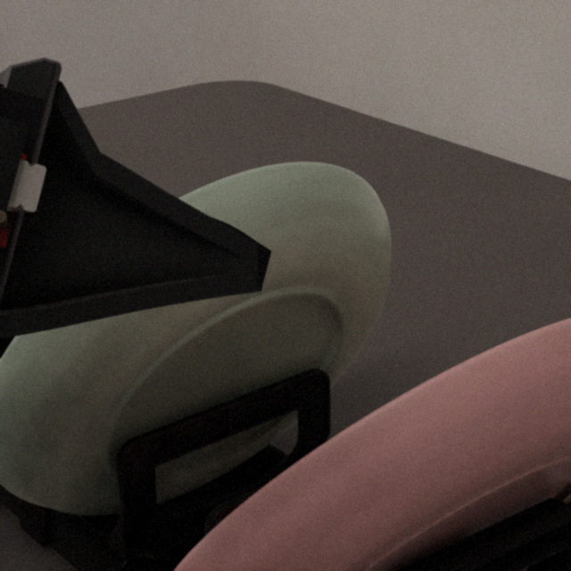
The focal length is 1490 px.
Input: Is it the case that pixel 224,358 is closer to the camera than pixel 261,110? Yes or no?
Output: Yes
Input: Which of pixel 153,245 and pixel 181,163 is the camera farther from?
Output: pixel 181,163
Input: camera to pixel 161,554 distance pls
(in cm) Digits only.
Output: 64.5
